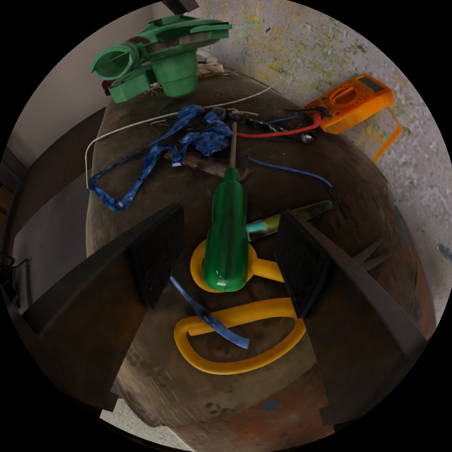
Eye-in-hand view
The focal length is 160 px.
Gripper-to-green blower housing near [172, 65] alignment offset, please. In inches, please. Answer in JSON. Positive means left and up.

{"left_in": 3.1, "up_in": 7.1}

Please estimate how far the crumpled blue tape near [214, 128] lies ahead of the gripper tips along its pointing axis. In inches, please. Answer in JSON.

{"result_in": 3.2}

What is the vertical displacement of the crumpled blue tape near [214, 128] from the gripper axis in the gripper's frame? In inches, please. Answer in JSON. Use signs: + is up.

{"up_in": 2.7}

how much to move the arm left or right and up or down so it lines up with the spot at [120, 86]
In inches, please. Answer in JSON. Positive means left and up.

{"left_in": 5.7, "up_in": 6.2}

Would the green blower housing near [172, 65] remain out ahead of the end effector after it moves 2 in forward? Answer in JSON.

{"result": true}

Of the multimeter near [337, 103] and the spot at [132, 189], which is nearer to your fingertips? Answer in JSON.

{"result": "spot at [132, 189]"}

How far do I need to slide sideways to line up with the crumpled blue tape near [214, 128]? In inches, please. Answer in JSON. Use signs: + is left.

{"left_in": 0.7}

